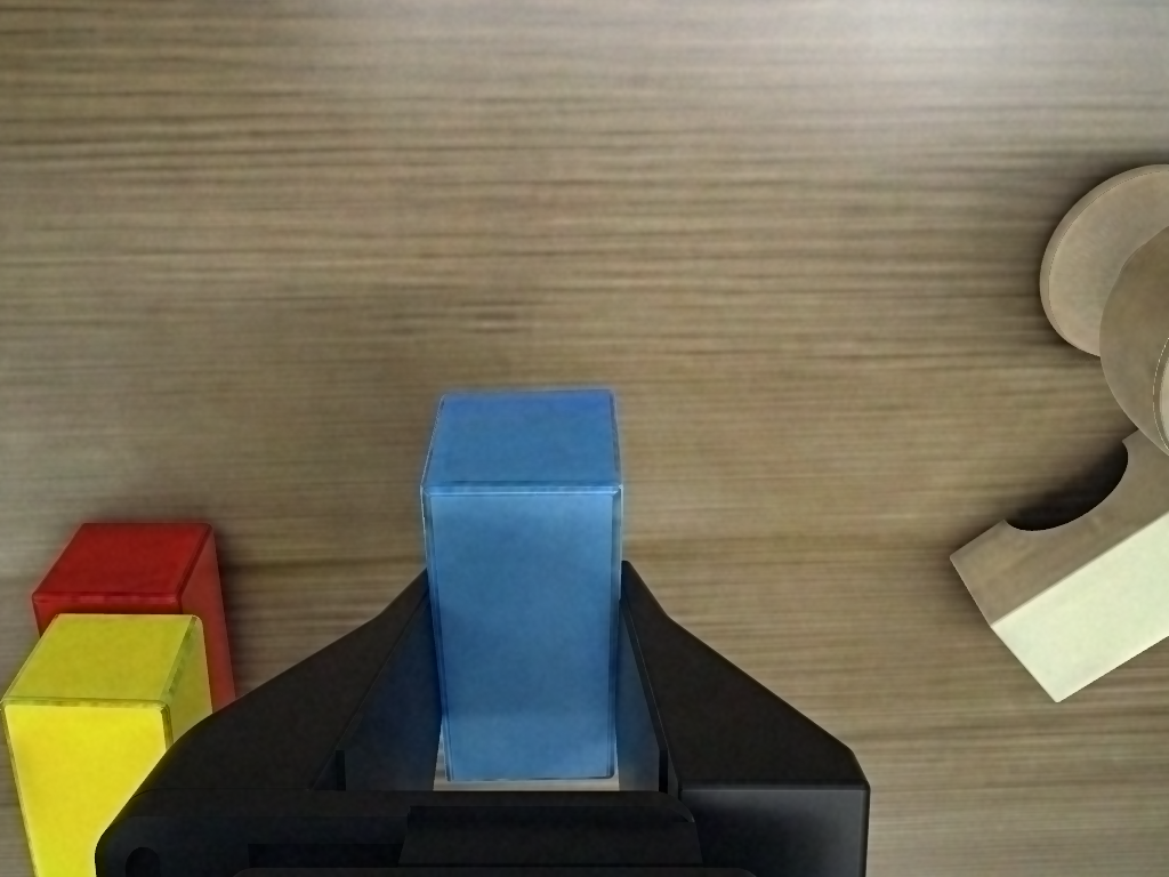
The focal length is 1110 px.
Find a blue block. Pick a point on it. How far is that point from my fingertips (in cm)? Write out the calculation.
Where the fingertips would meet: pixel (537, 594), depth ≈ 19.5 cm
Blue block: pixel (537, 497), depth ≈ 16.4 cm
Forward = object depth - fingertip depth = 16.4 - 19.5 = -3.1 cm
Right of the fingertips ≈ 0.1 cm
Down from the fingertips ≈ -1.9 cm
Distance = √(forward² + right² + down²) = √((-3.1)² + 0.1² + (-1.9)²) = 3.6 cm
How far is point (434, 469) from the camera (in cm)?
16.7
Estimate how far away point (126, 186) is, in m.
0.221
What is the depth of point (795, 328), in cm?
24.0
